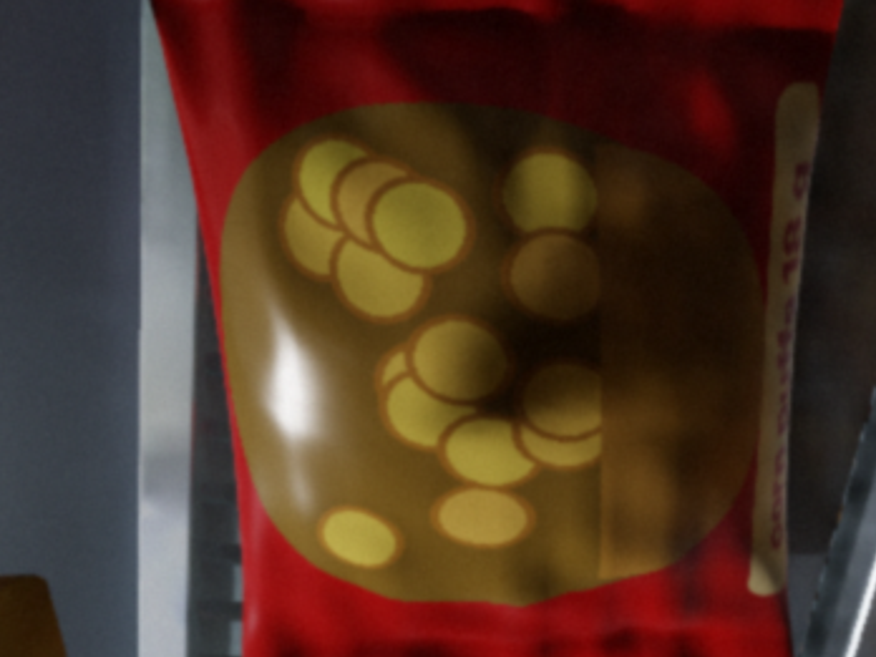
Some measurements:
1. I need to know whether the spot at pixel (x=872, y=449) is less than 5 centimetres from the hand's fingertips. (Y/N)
N.
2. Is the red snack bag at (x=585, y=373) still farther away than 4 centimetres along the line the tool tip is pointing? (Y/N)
N.
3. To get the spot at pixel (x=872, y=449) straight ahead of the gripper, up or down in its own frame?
down
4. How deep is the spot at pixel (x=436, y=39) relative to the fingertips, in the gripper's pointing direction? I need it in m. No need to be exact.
0.04
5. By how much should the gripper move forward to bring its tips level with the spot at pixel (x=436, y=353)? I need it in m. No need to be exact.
0.02
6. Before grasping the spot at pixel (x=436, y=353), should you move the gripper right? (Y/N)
N.
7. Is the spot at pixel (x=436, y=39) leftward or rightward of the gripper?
left
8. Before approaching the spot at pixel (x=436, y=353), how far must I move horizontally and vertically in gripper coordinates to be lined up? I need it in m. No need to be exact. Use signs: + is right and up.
(-0.01, 0.02)
